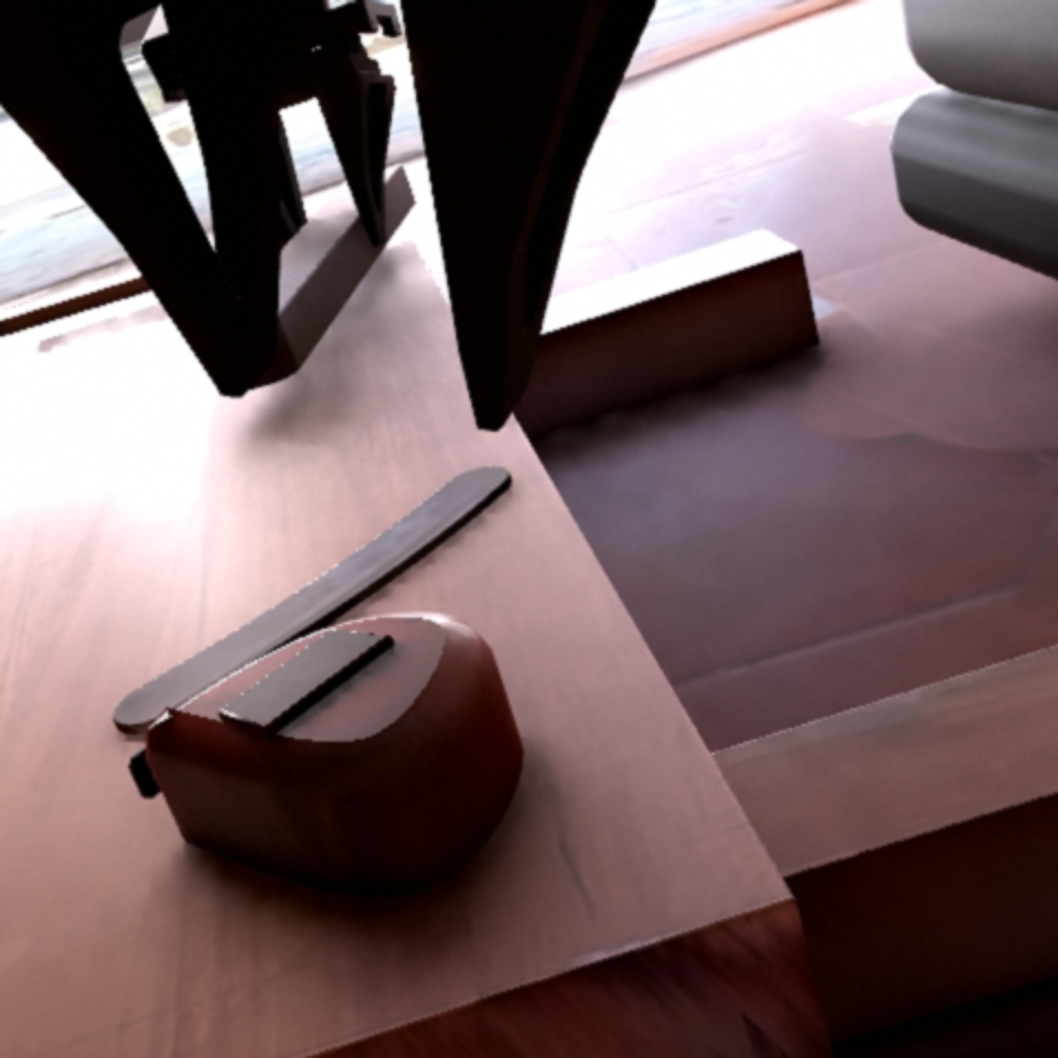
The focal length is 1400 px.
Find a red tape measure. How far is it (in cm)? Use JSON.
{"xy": [341, 789], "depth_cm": 25.1}
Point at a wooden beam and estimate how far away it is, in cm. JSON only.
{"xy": [758, 277], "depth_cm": 71.4}
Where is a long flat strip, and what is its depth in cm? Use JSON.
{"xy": [353, 574], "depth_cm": 38.2}
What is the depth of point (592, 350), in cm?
72.0
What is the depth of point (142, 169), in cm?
18.6
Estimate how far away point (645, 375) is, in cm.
72.8
